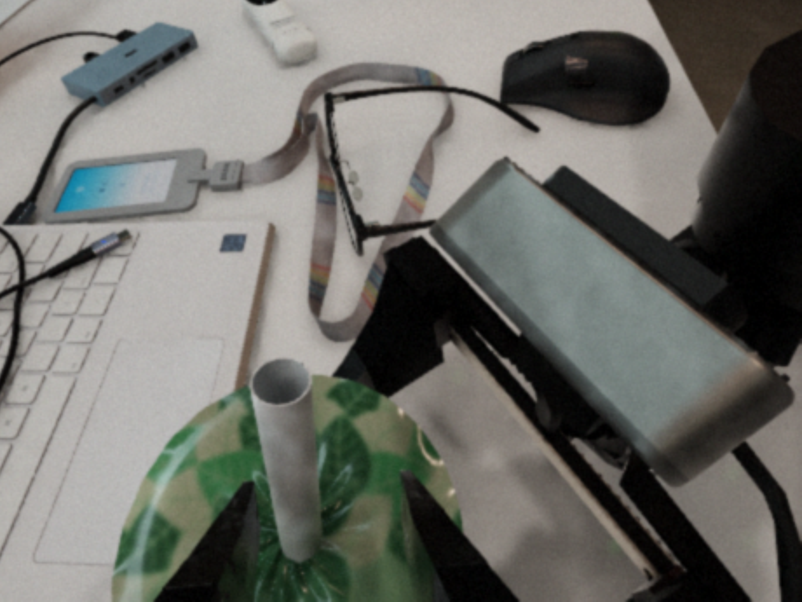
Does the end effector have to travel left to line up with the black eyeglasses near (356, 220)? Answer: No
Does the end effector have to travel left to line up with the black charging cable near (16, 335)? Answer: Yes
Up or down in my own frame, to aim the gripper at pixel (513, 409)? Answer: Down
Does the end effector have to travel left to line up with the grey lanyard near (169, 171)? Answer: Yes
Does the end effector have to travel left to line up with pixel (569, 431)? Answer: No
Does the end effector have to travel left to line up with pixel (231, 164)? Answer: Yes
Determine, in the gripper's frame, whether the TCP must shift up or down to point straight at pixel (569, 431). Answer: Down
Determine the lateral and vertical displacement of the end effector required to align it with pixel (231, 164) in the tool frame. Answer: Left 7.1 cm / up 1.8 cm
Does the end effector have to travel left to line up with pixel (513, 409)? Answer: No
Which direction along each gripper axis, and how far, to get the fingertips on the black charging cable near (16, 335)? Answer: Left 17.6 cm / down 5.6 cm / forward 18.3 cm
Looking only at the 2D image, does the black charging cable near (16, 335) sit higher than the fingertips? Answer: Yes
